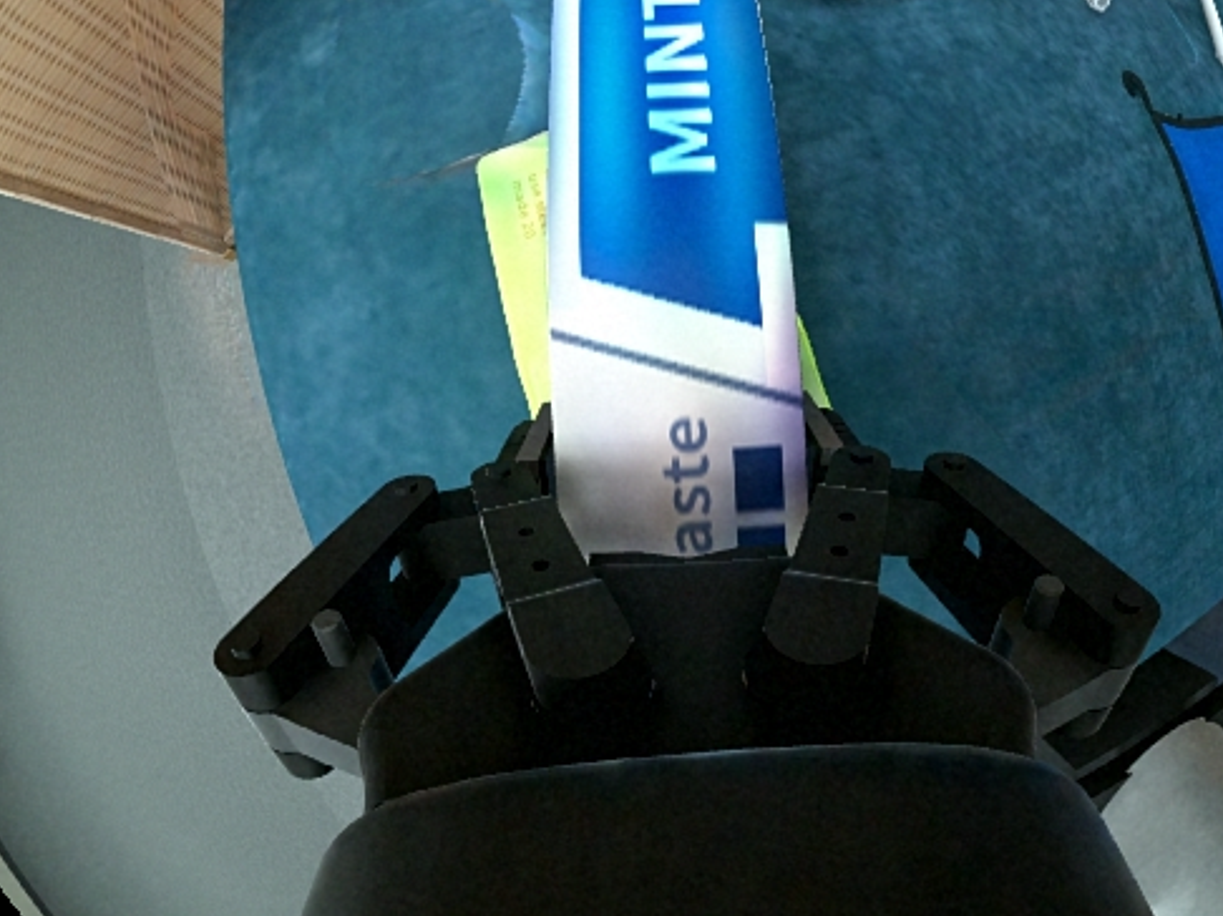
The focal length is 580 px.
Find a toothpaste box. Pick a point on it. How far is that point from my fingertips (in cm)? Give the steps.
Where the fingertips would meet: at (676, 434), depth ≈ 15.4 cm
Toothpaste box: at (637, 142), depth ≈ 12.2 cm
Forward = object depth - fingertip depth = 12.2 - 15.4 = -3.2 cm
Right of the fingertips ≈ -0.9 cm
Down from the fingertips ≈ -6.7 cm
Total distance = √(forward² + right² + down²) = √((-3.2)² + (-0.9)² + (-6.7)²) = 7.5 cm
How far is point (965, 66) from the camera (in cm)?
24.8
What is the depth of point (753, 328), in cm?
12.3
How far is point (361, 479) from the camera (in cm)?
24.3
